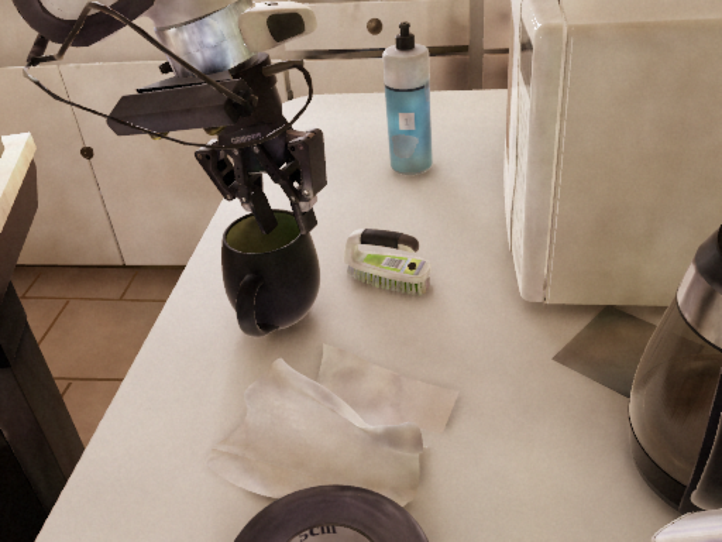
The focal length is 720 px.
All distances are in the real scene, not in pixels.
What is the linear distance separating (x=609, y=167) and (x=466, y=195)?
34.2cm

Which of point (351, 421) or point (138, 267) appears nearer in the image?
point (351, 421)

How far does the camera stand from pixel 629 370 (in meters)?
0.701

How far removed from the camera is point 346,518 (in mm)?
538

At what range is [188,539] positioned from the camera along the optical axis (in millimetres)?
591

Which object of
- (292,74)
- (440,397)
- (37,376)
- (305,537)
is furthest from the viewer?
(292,74)

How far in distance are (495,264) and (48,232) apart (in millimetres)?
1665

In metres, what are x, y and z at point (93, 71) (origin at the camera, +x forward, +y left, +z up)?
(1.794, 0.663, 0.495)

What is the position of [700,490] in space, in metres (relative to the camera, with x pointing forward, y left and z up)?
(0.470, -0.220, -0.143)

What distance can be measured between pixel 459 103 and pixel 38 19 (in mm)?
806

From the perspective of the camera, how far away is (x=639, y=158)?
2.144 feet

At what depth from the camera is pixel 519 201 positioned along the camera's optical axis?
29.57 inches

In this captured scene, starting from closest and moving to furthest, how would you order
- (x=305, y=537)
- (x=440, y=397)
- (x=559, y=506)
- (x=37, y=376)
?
(x=305, y=537) → (x=559, y=506) → (x=440, y=397) → (x=37, y=376)

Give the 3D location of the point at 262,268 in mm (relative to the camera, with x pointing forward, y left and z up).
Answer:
(725, 98, 2)

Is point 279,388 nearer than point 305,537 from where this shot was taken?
No

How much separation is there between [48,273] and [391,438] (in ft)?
6.486

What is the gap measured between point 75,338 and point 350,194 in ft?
4.226

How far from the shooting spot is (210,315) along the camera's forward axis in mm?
827

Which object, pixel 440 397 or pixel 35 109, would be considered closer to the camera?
pixel 440 397

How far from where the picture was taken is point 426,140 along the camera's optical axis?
3.363 feet

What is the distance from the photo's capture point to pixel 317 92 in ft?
5.713

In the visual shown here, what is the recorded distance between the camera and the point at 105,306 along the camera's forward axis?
2.113 metres

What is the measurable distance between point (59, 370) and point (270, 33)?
60.85 inches
